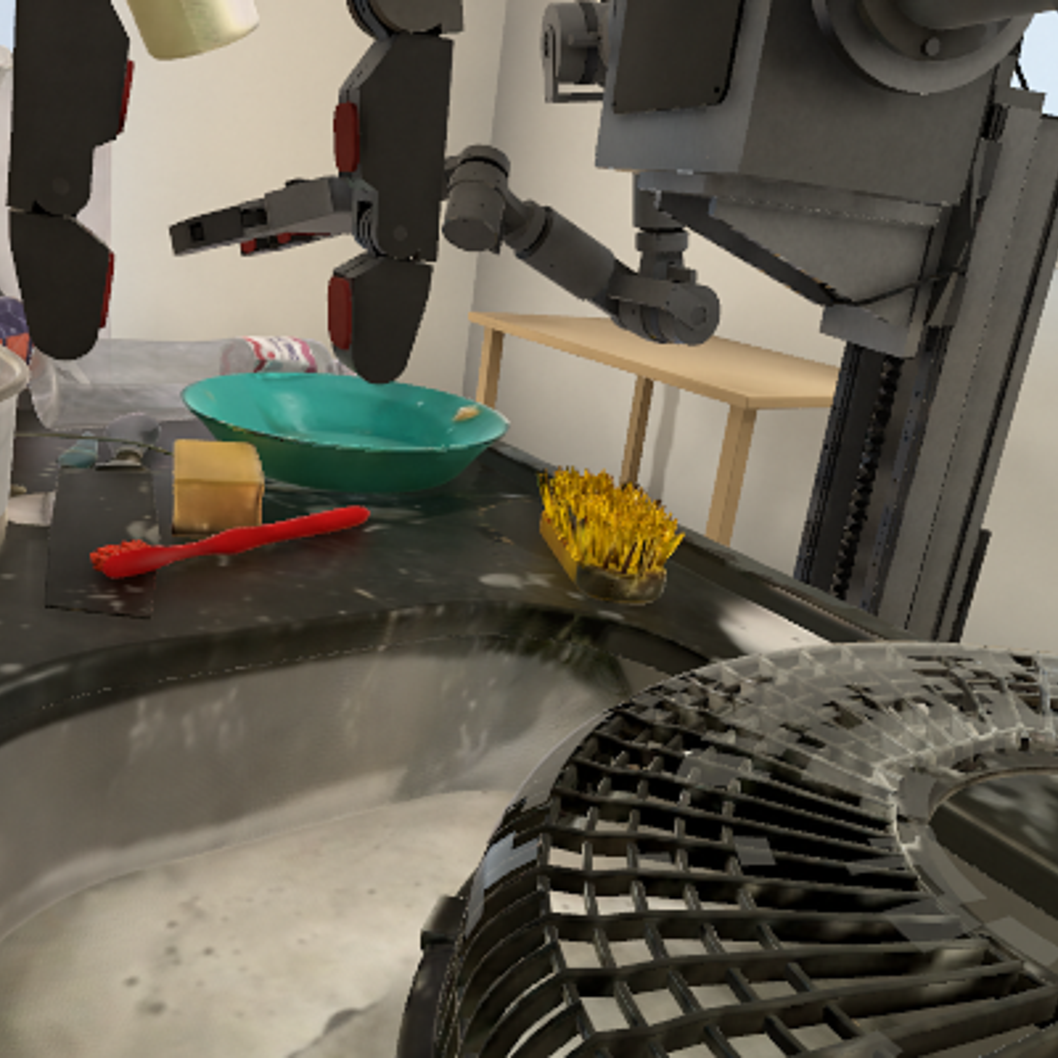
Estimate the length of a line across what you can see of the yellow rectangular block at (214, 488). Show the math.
Real span ≈ 4.5 cm
Edges: (175, 488), (264, 488)
Span in the image = 264 − 175 = 89 px
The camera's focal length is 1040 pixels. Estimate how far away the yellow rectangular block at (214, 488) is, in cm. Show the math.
Distance from the camera = focal length × real span ÷ span in the image = 1040 × 4.5 ÷ 89 = 52.6 cm
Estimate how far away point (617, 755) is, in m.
0.299
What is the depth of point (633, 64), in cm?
89.3
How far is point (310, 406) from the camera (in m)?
0.788
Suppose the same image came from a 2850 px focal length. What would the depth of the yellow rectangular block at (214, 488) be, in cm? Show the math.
Distance from the camera = focal length × real span ÷ span in the image = 2850 × 4.5 ÷ 89 = 144.1 cm
